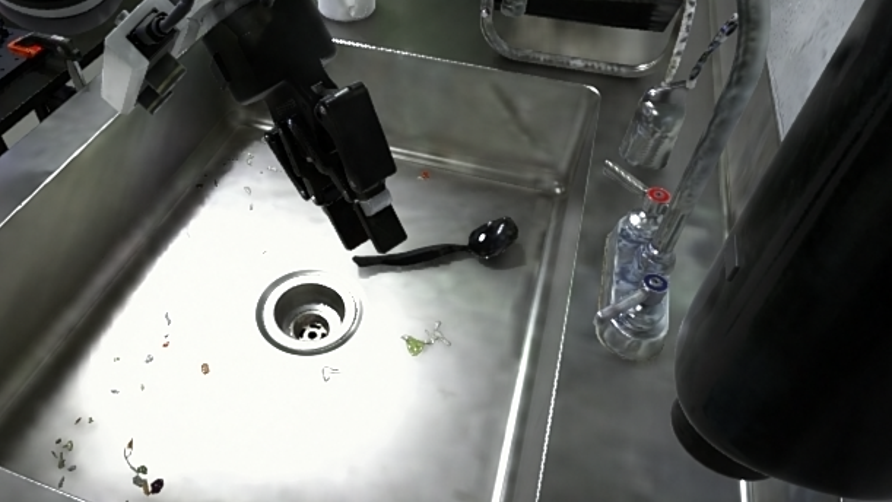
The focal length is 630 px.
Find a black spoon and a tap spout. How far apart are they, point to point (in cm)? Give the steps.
Black spoon: pixel (488, 237), depth: about 81.4 cm
Tap spout: pixel (719, 127), depth: about 41.8 cm
Gap across the image: about 10.5 cm
Depth gap = 81.4 - 41.8 = 39.6 cm
Distance = sqrt(gap across the image^2 + depth gap^2) = sqrt(10.5^2 + 39.6^2) = 41.0 cm
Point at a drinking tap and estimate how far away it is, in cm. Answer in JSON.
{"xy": [662, 127], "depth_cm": 62.9}
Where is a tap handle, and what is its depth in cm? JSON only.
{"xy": [651, 295], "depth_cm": 46.9}
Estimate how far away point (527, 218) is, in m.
0.848
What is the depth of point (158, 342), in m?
0.717
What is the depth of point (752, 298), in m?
0.240
